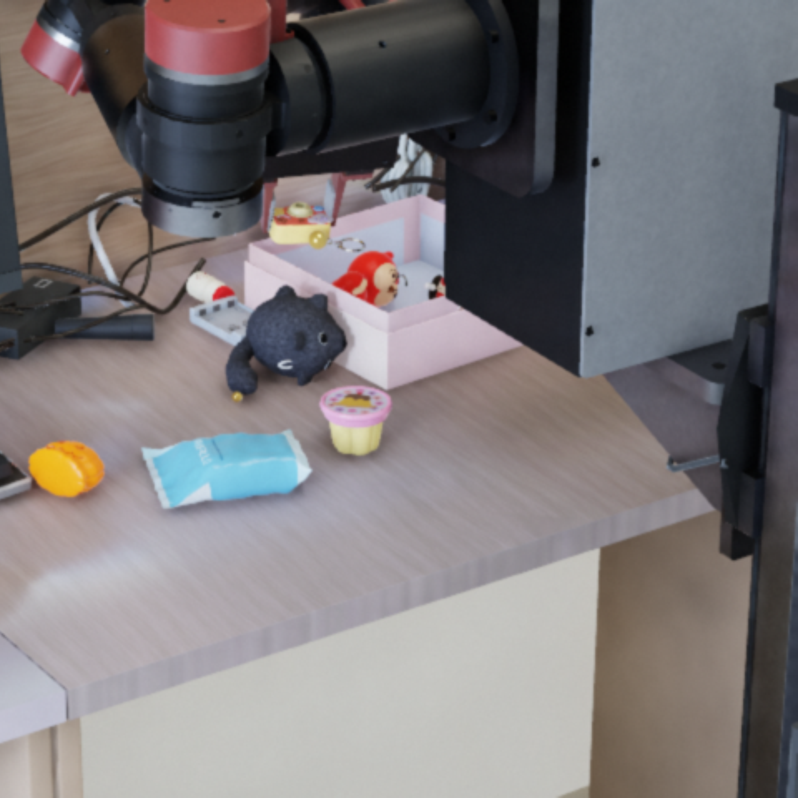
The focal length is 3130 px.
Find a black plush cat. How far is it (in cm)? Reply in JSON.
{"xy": [280, 338], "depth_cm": 257.5}
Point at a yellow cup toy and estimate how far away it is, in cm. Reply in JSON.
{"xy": [359, 411], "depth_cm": 245.2}
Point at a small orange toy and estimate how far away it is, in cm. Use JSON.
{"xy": [62, 471], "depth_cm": 239.8}
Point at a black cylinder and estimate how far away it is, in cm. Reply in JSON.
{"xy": [108, 331], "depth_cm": 266.6}
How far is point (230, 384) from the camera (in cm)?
256.9
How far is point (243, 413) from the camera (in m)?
2.545
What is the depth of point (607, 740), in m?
3.326
